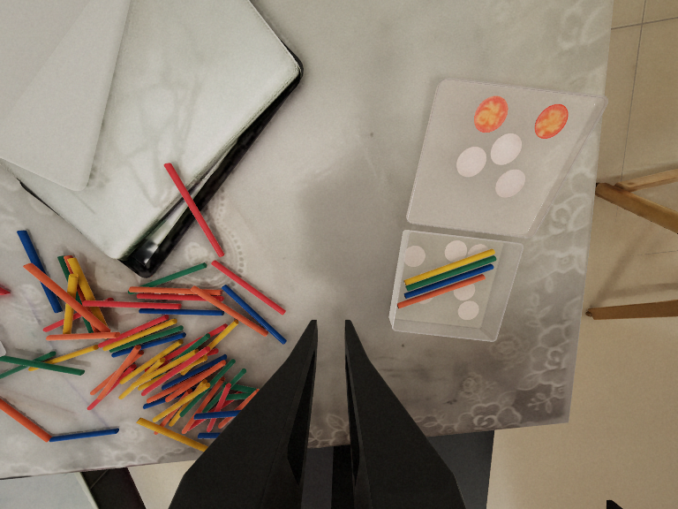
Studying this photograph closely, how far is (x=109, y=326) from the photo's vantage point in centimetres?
19.4

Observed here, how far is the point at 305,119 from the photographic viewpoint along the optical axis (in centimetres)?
15.4

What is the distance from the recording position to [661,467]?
2.651 ft

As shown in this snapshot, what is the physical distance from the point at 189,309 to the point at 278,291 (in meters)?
0.08

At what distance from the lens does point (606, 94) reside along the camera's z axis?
548 millimetres

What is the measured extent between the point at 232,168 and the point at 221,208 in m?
0.03

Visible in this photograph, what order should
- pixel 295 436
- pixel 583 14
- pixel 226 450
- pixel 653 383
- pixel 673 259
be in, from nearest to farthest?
1. pixel 226 450
2. pixel 295 436
3. pixel 583 14
4. pixel 673 259
5. pixel 653 383

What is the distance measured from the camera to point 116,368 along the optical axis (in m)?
0.20

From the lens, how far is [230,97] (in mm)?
142

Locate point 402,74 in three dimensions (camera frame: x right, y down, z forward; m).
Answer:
(0.045, -0.128, 0.147)

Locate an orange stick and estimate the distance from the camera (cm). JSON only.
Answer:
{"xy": [51, 283], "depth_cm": 16.5}

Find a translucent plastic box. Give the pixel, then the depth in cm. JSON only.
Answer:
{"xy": [497, 146], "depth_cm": 13.4}

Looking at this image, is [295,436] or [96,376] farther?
[96,376]

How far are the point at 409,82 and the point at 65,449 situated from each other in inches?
19.40

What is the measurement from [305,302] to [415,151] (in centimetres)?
15.3

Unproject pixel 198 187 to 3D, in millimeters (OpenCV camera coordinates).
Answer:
(-110, -52, 161)

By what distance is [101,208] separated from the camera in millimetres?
159

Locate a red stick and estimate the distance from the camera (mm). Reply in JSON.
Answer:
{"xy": [244, 283], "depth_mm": 178}

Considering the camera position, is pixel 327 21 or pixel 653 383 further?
pixel 653 383

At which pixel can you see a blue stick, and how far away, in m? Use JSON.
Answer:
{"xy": [199, 369], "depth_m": 0.197}

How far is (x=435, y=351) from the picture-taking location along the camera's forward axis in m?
0.19
